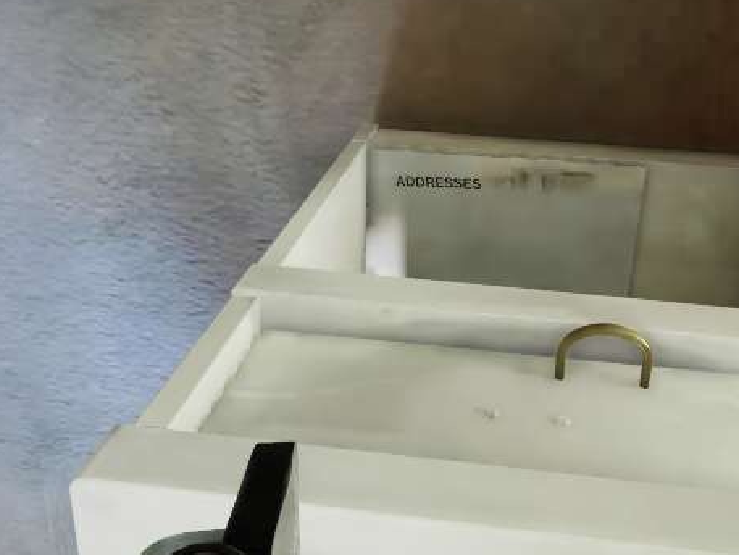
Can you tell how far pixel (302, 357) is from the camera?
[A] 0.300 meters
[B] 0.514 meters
[B]
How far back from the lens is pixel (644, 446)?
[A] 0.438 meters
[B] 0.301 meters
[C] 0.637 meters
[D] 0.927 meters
[A]
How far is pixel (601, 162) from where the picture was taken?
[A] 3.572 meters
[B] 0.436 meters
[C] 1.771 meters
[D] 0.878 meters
[D]
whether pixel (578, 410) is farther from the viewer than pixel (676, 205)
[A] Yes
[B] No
[B]
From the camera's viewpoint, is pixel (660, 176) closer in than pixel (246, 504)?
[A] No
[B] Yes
[A]
